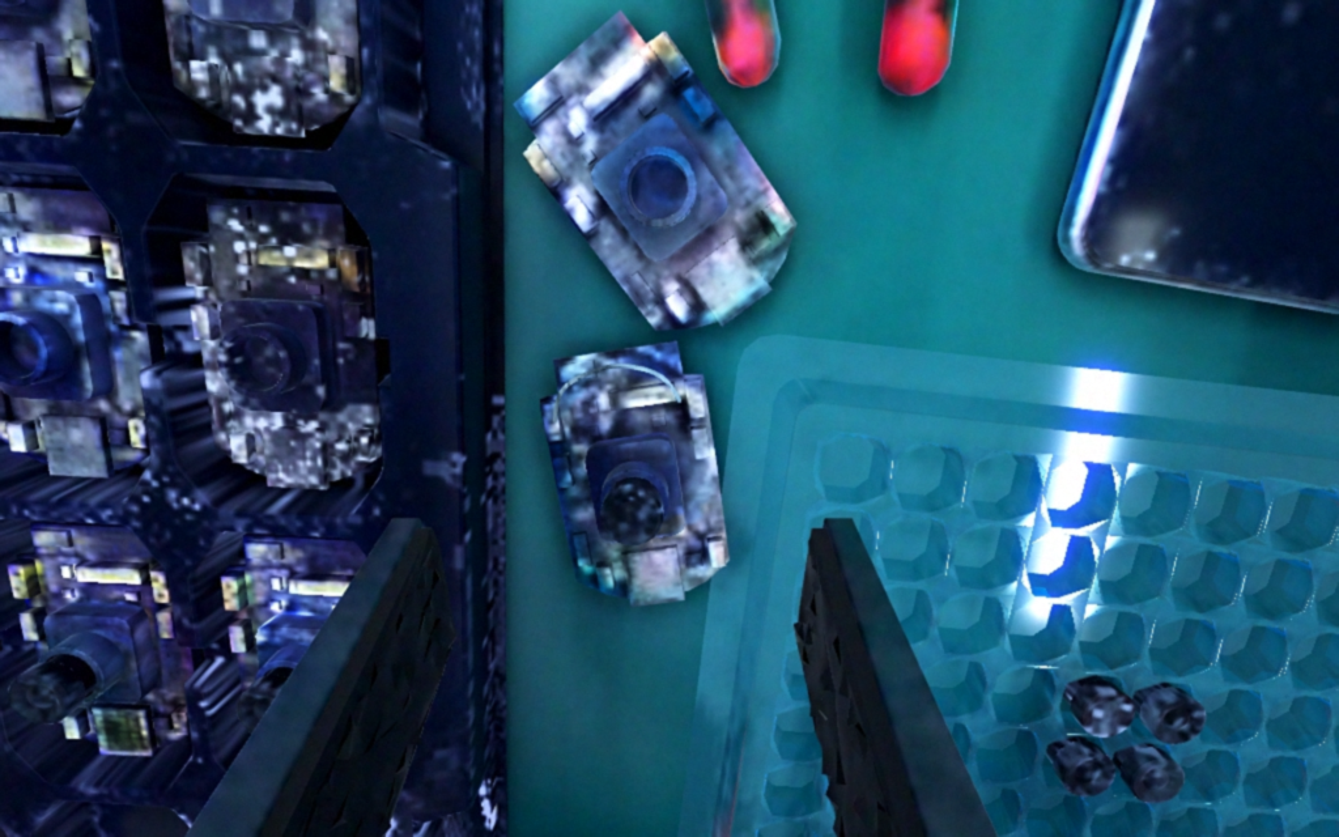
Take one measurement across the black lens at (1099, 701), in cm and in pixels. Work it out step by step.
Physical size ≈ 1.4 cm
Opposite edges: (1078, 723), (1117, 685)
Apparent size = √((1117 − 1078)² + (723 − 685)²) = 54 px
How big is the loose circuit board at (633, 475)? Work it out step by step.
Physical size ≈ 6.6 cm
Opposite edges: (615, 350), (653, 604)
Apparent size = √((653 − 615)² + (604 − 350)²) = 257 px
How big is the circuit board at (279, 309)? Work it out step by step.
Physical size ≈ 6.6 cm
Opposite edges: (272, 201), (291, 487)
Apparent size = √((291 − 272)² + (487 − 201)²) = 287 px
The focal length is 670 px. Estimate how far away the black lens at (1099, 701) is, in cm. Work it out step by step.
Depth = focal length × physical size ÷ apparent size = 670 × 1.4 ÷ 54 = 17.4 cm
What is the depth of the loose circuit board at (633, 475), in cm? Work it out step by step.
Depth = focal length × physical size ÷ apparent size = 670 × 6.6 ÷ 257 = 17.2 cm
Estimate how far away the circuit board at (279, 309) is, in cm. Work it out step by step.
Depth = focal length × physical size ÷ apparent size = 670 × 6.6 ÷ 287 = 15.4 cm
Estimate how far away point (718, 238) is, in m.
0.152
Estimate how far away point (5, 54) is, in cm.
13.8
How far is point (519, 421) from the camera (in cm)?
17.1
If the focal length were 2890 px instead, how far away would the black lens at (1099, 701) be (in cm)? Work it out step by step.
Depth = focal length × physical size ÷ apparent size = 2890 × 1.4 ÷ 54 = 74.9 cm
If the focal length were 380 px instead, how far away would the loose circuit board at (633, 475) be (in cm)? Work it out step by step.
Depth = focal length × physical size ÷ apparent size = 380 × 6.6 ÷ 257 = 9.8 cm
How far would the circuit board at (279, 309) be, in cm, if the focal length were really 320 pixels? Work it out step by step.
Depth = focal length × physical size ÷ apparent size = 320 × 6.6 ÷ 287 = 7.4 cm
